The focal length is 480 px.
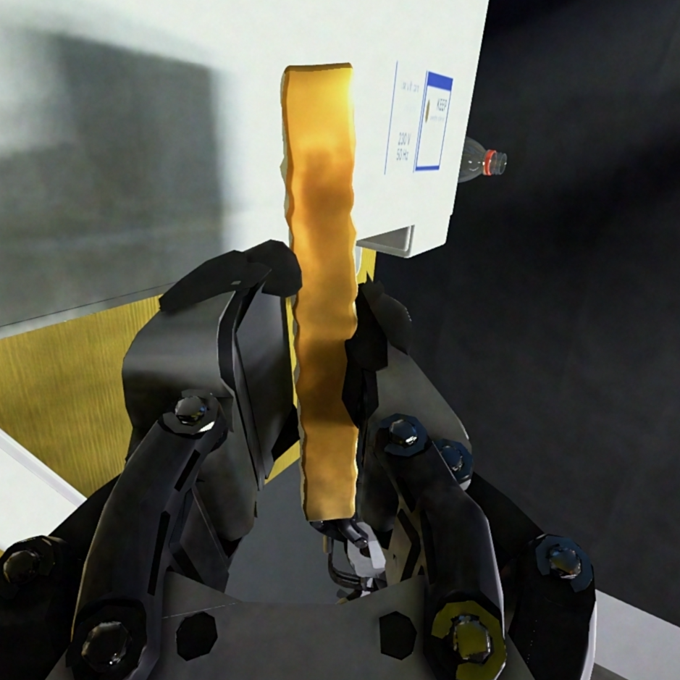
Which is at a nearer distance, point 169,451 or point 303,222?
point 169,451

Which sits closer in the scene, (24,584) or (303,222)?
(24,584)

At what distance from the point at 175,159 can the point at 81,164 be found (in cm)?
3.8

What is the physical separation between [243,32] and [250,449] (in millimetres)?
182

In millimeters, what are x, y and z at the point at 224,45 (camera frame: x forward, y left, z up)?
(197, 46, 118)

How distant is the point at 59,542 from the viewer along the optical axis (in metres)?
0.077

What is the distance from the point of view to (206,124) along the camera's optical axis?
20.1 centimetres

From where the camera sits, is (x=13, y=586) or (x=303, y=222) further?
(x=303, y=222)

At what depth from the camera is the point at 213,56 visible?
19.4 centimetres

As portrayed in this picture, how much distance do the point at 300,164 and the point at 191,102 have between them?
0.409 ft

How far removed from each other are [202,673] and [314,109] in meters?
0.091

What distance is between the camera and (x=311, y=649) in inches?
2.41

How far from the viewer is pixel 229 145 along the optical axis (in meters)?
0.213

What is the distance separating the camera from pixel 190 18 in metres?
0.182

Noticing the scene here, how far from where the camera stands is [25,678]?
2.49 inches

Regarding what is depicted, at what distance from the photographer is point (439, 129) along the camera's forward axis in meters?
0.379

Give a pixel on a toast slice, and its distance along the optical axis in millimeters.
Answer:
[333,139], 93 millimeters

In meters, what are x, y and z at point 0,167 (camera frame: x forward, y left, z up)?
(0.145, 0.101, 0.051)
